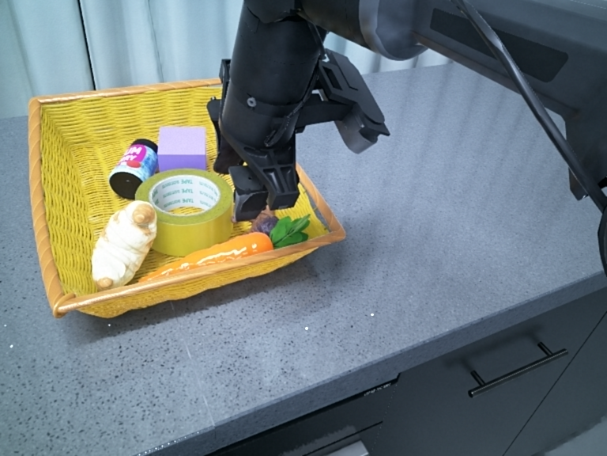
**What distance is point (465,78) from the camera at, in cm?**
about 104.4cm

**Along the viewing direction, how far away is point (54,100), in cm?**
about 64.9cm

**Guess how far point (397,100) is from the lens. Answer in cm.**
about 93.3cm

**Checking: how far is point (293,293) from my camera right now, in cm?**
about 53.6cm

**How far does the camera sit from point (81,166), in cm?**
about 67.8cm

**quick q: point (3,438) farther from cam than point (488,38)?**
yes

